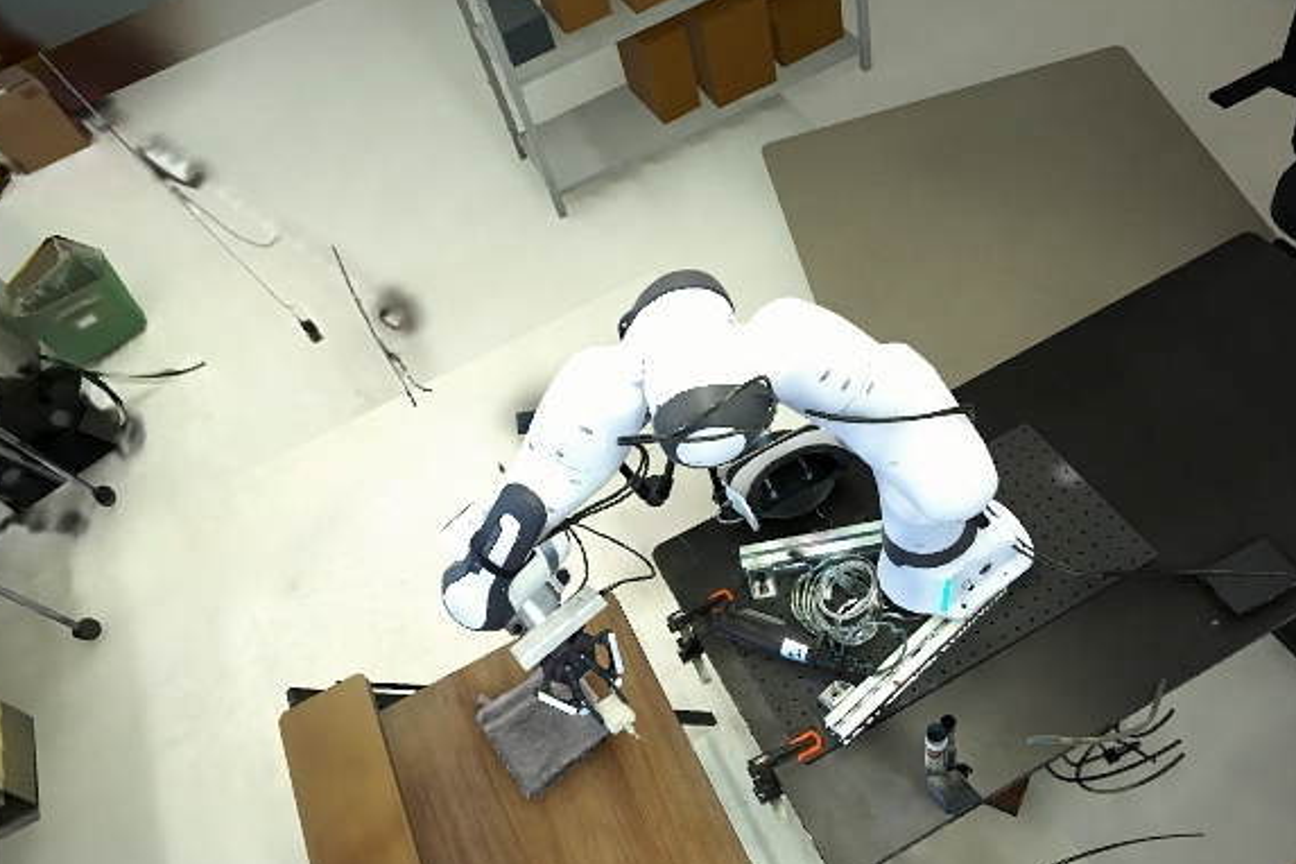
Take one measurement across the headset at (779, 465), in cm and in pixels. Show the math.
True size ≈ 9.4 cm
Endpoints: (766, 445), (799, 495)
Apparent size = √((799 − 766)² + (495 − 445)²) = 60 px
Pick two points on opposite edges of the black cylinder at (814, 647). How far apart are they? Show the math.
True size ≈ 25.1 cm
Endpoints: (715, 614), (874, 667)
Apparent size = √((874 − 715)² + (667 − 614)²) = 168 px
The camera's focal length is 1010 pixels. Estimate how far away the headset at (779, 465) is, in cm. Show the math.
Depth = focal length × true size / apparent size = 1010 × 9.4 / 60 = 158.2 cm
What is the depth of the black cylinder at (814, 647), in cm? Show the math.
Depth = focal length × true size / apparent size = 1010 × 25.1 / 168 = 150.9 cm
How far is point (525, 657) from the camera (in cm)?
127.9
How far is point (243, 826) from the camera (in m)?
2.382
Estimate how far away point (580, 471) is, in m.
1.070
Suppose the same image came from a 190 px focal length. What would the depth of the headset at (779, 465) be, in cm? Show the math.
Depth = focal length × true size / apparent size = 190 × 9.4 / 60 = 29.8 cm
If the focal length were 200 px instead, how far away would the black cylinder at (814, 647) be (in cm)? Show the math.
Depth = focal length × true size / apparent size = 200 × 25.1 / 168 = 29.9 cm
